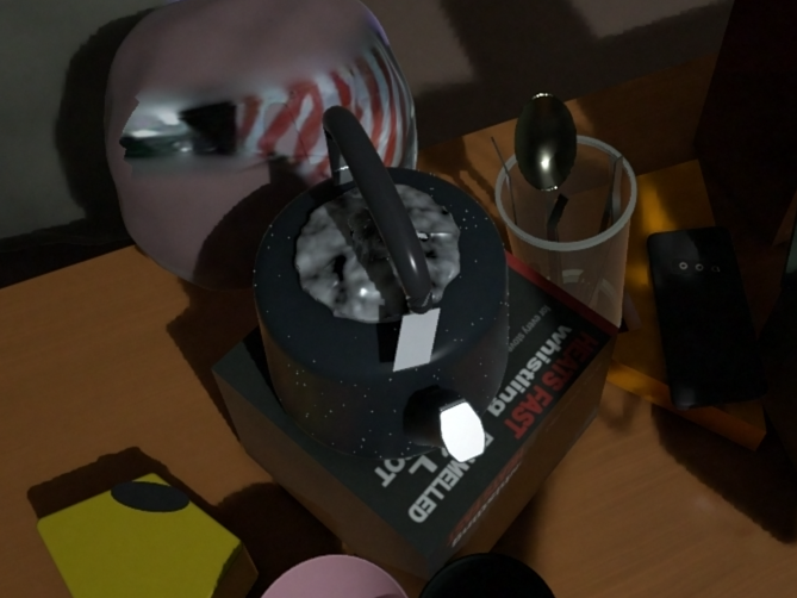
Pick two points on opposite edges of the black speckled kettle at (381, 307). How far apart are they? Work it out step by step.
Real size ≈ 17.6 cm
Opposite edges: (344, 453), (417, 170)
Size in pixels = √((417 - 344)² + (453 - 170)²) = 292 px
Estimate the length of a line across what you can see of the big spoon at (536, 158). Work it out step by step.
Real size ≈ 4.4 cm
Opposite edges: (516, 158), (575, 158)
Size in pixels = 575 - 516 = 59 px
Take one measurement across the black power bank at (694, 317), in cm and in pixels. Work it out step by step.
Real size ≈ 7.4 cm
Opposite edges: (658, 323), (749, 309)
Size in pixels = √((749 - 658)² + (323 - 309)²) = 92 px
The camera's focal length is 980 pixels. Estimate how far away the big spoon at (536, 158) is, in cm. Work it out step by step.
Depth = focal length × real size / size in pixels = 980 × 4.4 / 59 = 73.1 cm
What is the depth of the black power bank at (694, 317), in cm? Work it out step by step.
Depth = focal length × real size / size in pixels = 980 × 7.4 / 92 = 78.8 cm
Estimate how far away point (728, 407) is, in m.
0.738
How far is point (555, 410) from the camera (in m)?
0.637
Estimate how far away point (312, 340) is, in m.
0.533
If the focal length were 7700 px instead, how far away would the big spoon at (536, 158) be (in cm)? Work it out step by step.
Depth = focal length × real size / size in pixels = 7700 × 4.4 / 59 = 574.2 cm
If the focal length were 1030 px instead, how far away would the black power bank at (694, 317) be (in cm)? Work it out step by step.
Depth = focal length × real size / size in pixels = 1030 × 7.4 / 92 = 82.8 cm
